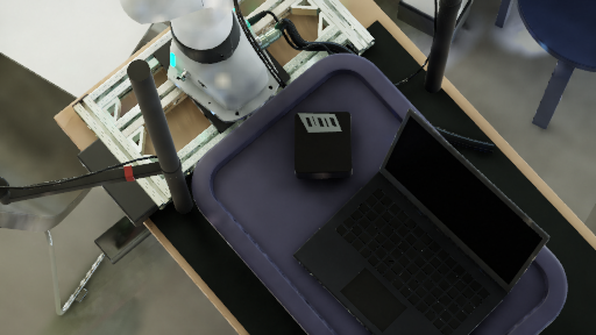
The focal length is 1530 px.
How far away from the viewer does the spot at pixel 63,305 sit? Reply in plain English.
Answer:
From the viewpoint of this photo, the spot at pixel 63,305 is 3.67 meters away.
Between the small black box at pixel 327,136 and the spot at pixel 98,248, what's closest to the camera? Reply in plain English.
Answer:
In the depth comparison of the small black box at pixel 327,136 and the spot at pixel 98,248, the closer one is the small black box at pixel 327,136.
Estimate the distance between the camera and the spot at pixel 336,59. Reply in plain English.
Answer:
The spot at pixel 336,59 appears at a camera distance of 2.70 meters.
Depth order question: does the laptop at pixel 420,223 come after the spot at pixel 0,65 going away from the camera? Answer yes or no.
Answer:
No.
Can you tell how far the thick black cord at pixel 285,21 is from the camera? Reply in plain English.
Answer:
The thick black cord at pixel 285,21 sits 2.85 meters from the camera.
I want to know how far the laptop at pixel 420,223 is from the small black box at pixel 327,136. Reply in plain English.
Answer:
The laptop at pixel 420,223 and the small black box at pixel 327,136 sit about 0.22 meters from each other.
